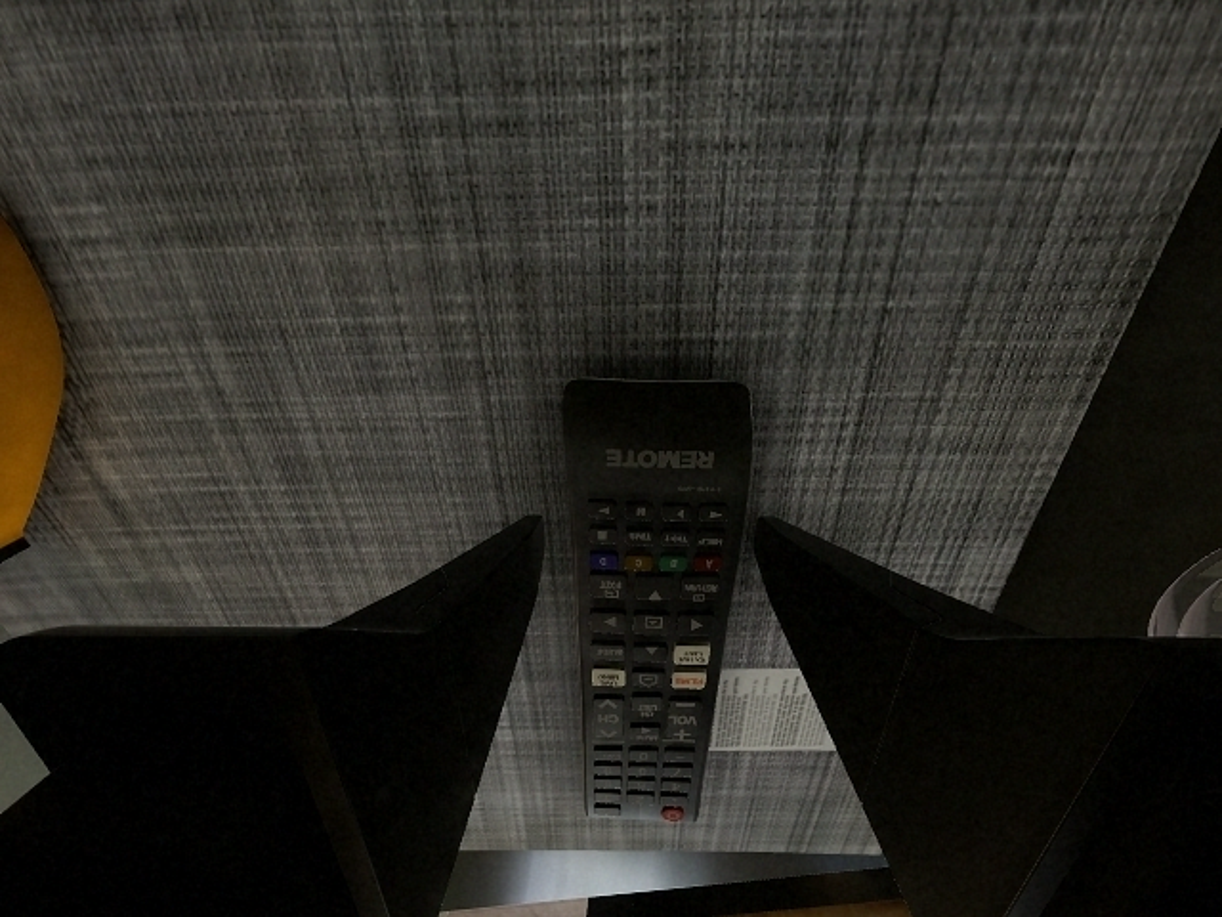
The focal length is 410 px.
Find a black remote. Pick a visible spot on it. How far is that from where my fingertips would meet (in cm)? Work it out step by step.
Where the fingertips would meet: pixel (649, 535), depth ~ 10.9 cm
Black remote: pixel (646, 618), depth ~ 10.7 cm
Ahead = object depth - fingertip depth = 10.7 - 10.9 = -0.2 cm
Right of the fingertips ~ -0.1 cm
Down from the fingertips ~ 2.2 cm
Distance = sqrt(ahead**2 + right**2 + down**2) = sqrt((-0.2)**2 + (-0.1)**2 + 2.2**2) = 2.2 cm
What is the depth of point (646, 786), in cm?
13.9
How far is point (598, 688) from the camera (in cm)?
12.1
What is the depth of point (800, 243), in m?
0.089
